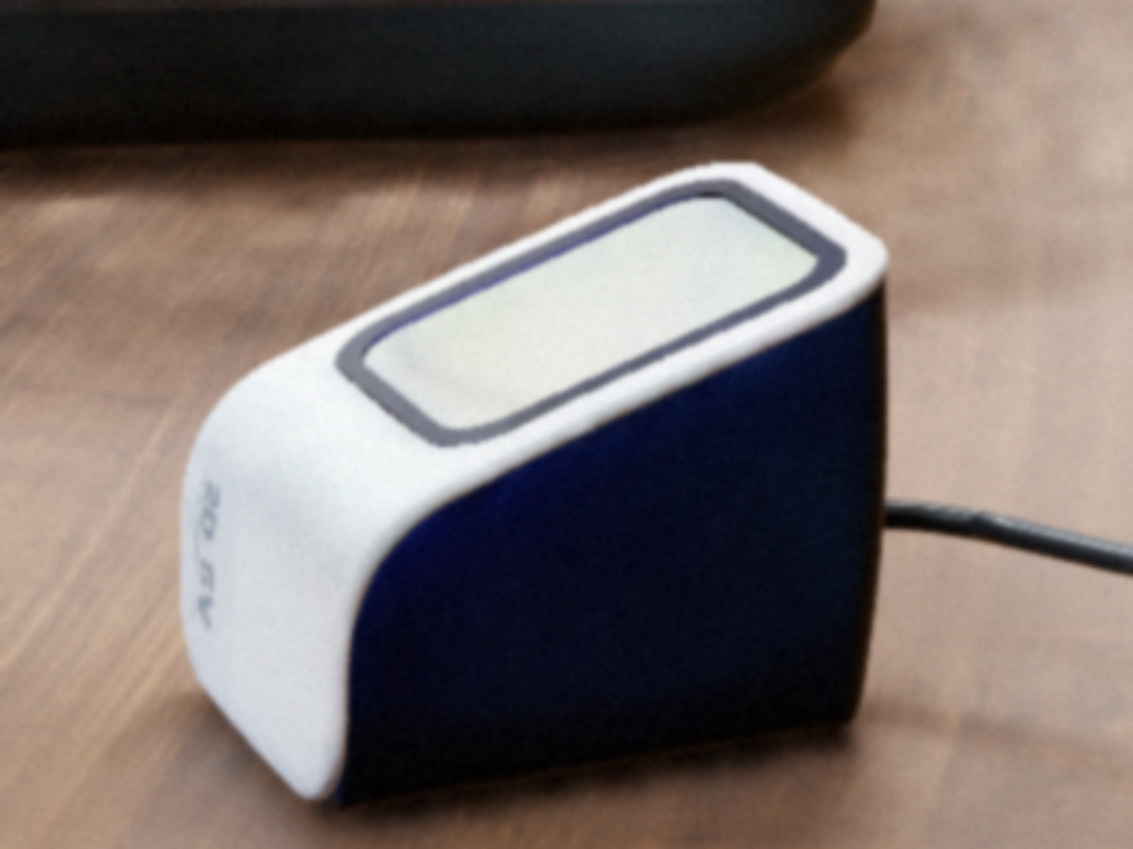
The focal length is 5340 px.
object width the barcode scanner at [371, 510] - 0.13 m.
